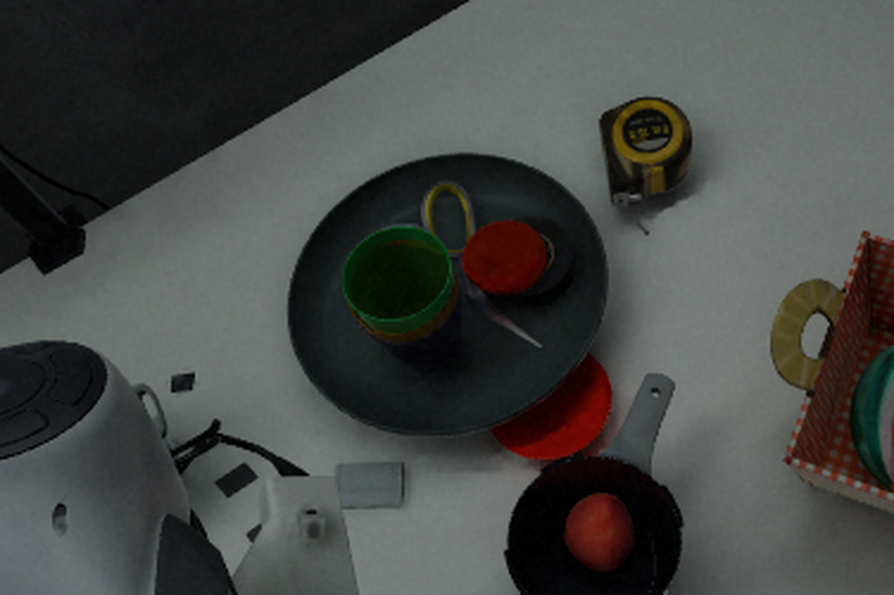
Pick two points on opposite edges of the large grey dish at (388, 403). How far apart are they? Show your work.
Real size ~ 25.2 cm
Edges: (287, 295), (608, 295)
Apparent size = 608 - 287 = 321 px
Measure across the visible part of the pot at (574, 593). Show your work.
Real size ~ 11.2 cm
Edges: (509, 522), (679, 511)
Apparent size = sqrt((679 - 509)**2 + (522 - 511)**2) = 170 px
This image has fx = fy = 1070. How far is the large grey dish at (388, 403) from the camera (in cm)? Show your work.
Depth = focal length * real size / apparent size = 1070 * 25.2 / 321 = 84.0 cm
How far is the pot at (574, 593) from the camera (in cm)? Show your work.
Depth = focal length * real size / apparent size = 1070 * 11.2 / 170 = 70.5 cm
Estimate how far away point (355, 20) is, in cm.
145.4
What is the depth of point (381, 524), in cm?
79.2
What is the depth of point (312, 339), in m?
0.83
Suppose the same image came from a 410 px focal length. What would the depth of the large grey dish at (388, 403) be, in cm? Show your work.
Depth = focal length * real size / apparent size = 410 * 25.2 / 321 = 32.2 cm
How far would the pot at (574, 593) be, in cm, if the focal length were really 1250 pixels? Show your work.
Depth = focal length * real size / apparent size = 1250 * 11.2 / 170 = 82.4 cm
